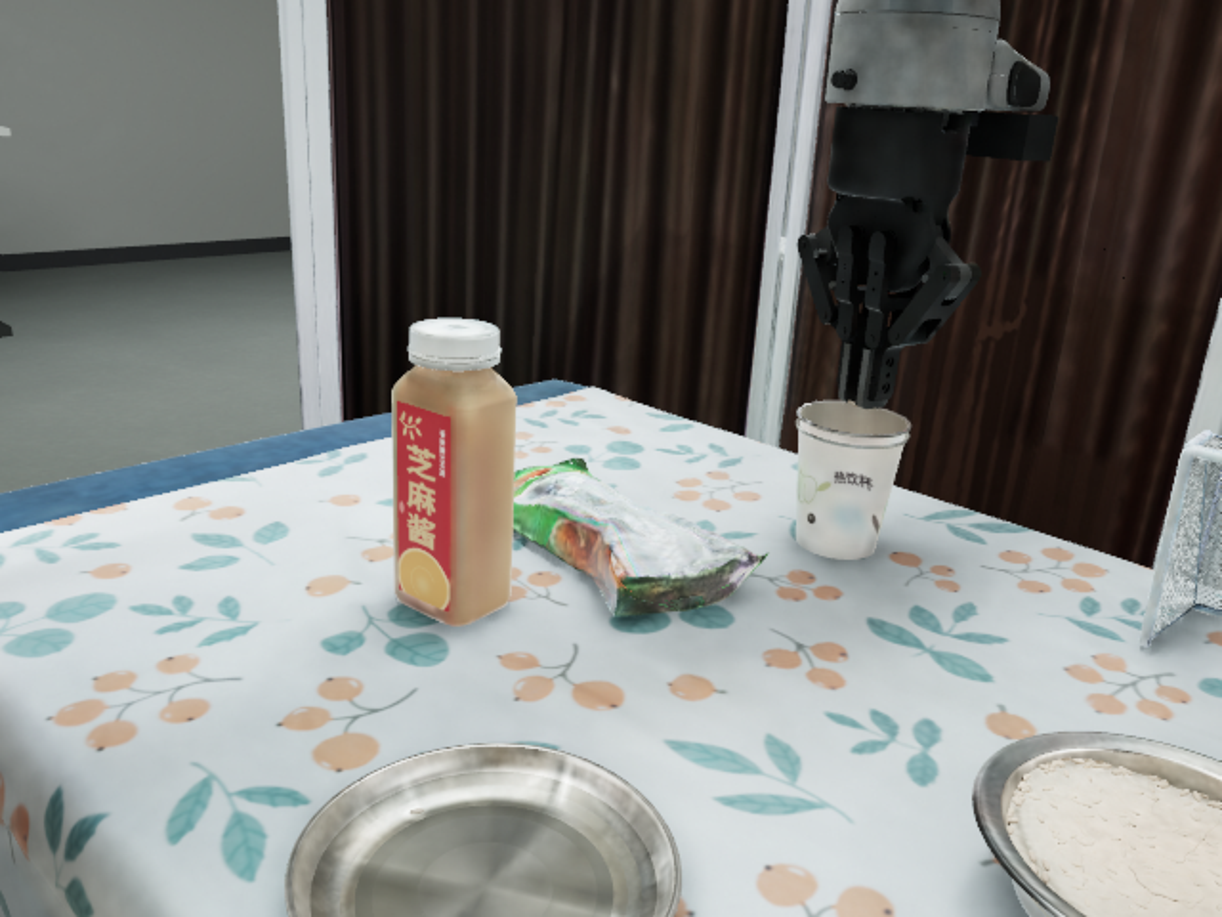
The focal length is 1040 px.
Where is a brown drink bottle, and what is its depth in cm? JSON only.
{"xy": [457, 501], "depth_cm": 52.8}
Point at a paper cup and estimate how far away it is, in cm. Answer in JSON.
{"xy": [877, 428], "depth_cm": 68.8}
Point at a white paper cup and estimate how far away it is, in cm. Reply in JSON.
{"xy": [854, 480], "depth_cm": 64.2}
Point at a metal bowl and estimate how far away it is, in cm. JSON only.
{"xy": [988, 809], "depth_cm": 37.6}
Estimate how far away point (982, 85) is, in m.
0.560
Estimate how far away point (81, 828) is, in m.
0.404
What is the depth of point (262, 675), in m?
0.499
